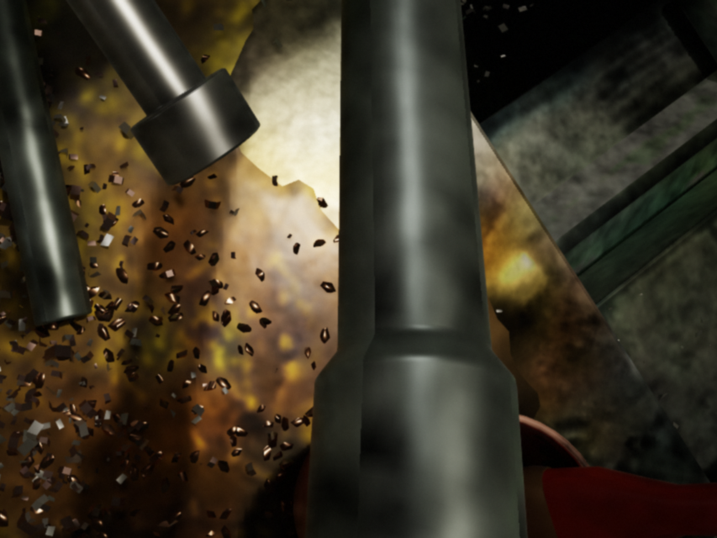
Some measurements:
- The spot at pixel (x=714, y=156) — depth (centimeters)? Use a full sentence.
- Measured from the camera, the spot at pixel (x=714, y=156) is 37.7 cm away.
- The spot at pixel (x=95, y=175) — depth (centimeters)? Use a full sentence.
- Measured from the camera, the spot at pixel (x=95, y=175) is 21.6 cm away.
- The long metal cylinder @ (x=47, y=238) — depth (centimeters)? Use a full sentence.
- Measured from the camera, the long metal cylinder @ (x=47, y=238) is 20.1 cm away.
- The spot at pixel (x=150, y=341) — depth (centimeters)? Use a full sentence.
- Measured from the camera, the spot at pixel (x=150, y=341) is 21.7 cm away.
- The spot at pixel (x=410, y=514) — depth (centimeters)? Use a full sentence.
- Measured from the camera, the spot at pixel (x=410, y=514) is 8.6 cm away.
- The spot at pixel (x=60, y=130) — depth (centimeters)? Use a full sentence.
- Measured from the camera, the spot at pixel (x=60, y=130) is 21.5 cm away.
